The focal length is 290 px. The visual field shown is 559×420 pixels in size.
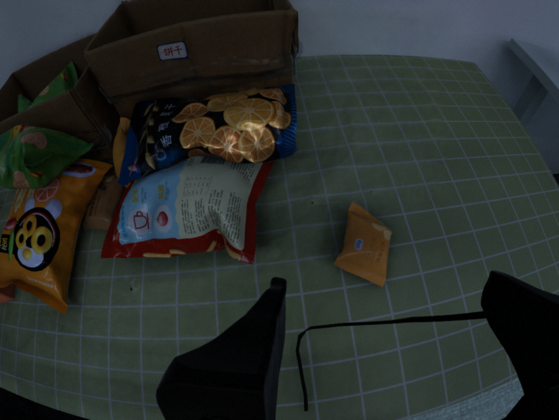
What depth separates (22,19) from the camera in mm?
318

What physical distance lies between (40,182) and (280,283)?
1.199ft

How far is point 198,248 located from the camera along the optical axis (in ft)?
1.01

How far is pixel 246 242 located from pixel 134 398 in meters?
0.23

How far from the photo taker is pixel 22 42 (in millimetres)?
359

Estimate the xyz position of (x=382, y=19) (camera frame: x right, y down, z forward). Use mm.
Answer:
(200, -367, 456)

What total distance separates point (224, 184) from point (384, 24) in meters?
0.46

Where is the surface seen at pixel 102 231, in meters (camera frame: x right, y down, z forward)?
(-0.250, 0.030, 0.359)

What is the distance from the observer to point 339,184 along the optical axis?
1.217 feet

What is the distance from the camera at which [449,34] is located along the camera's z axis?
1.547 ft

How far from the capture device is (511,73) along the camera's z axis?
1.778 feet

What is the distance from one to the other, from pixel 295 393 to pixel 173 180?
0.26 metres

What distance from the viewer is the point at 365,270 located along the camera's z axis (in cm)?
29.9

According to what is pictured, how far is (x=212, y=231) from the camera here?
301mm

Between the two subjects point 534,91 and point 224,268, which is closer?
point 224,268

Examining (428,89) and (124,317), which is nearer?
(124,317)

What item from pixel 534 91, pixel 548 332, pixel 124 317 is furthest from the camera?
pixel 534 91
